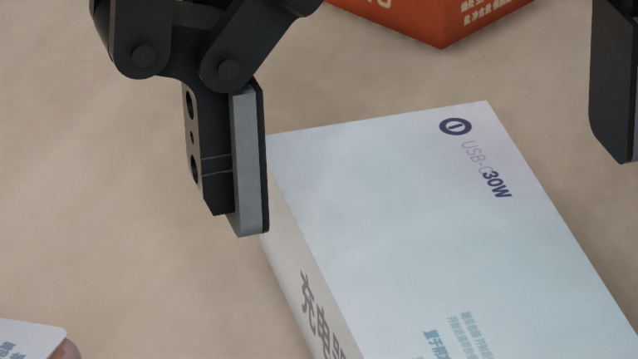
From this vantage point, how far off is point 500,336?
It's roughly 46.0 centimetres from the lens.

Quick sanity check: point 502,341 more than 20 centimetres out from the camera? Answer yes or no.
yes

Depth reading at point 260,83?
I'd estimate 62.9 centimetres.

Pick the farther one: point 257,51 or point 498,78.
The more distant is point 498,78.

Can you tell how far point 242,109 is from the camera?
Maybe 44.8 centimetres.

